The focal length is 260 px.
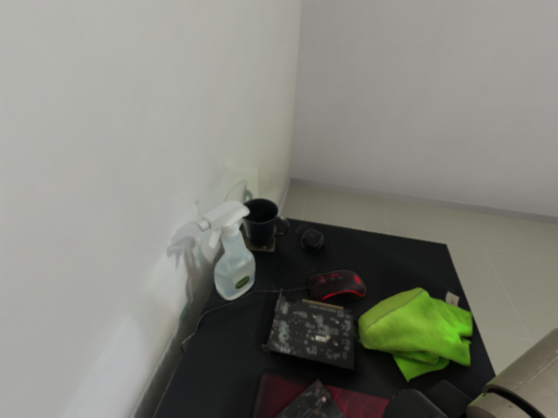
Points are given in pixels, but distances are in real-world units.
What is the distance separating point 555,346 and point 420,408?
145 mm

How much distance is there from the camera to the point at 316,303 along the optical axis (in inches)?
21.02

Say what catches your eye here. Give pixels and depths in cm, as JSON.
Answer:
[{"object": "red mouse mat", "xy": [278, 396], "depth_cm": 43.8}, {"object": "graphics card", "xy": [335, 326], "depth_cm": 50.0}, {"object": "black red mouse", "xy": [345, 287], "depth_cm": 56.8}, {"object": "small black case", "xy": [310, 242], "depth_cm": 67.2}, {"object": "black mug", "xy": [258, 208], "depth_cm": 68.7}, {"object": "spray bottle", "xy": [237, 256], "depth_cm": 50.5}]

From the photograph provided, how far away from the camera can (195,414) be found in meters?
0.42

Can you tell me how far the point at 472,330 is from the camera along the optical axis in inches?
21.19

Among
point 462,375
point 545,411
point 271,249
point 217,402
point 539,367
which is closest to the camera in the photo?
point 545,411

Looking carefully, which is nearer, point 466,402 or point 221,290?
point 466,402

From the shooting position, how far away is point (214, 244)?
17.71 inches

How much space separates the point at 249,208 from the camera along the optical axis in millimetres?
676

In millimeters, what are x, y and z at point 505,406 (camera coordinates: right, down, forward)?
(191, 167, 219)

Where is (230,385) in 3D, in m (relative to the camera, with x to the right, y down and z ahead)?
(-0.084, 0.306, 0.451)

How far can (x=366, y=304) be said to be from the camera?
57.5 centimetres

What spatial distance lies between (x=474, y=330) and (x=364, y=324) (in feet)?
0.78

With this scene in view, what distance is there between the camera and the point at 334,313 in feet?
1.70

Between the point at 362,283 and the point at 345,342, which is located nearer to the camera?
the point at 345,342

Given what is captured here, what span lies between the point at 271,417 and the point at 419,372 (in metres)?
0.28

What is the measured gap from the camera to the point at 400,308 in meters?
0.53

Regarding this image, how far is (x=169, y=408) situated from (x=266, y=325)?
0.21 meters
